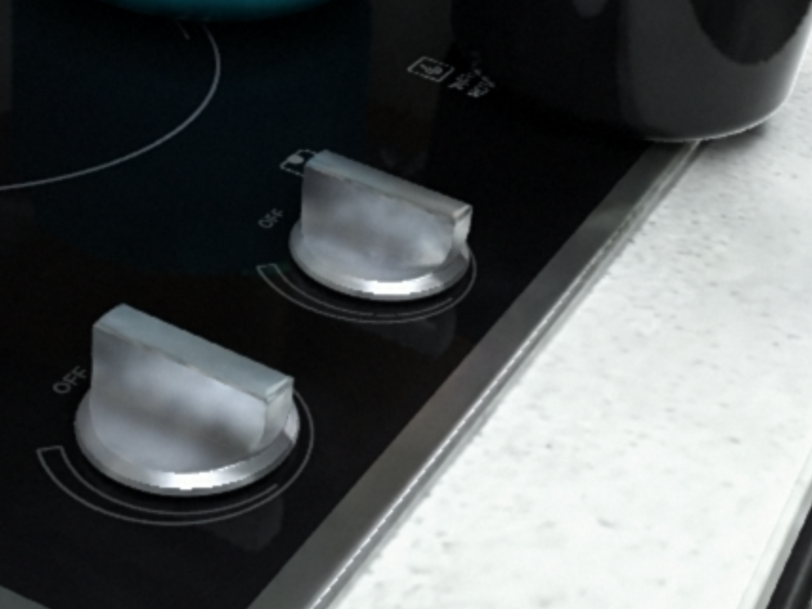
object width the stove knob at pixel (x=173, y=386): 4 centimetres
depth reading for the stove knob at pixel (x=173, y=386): 30 centimetres
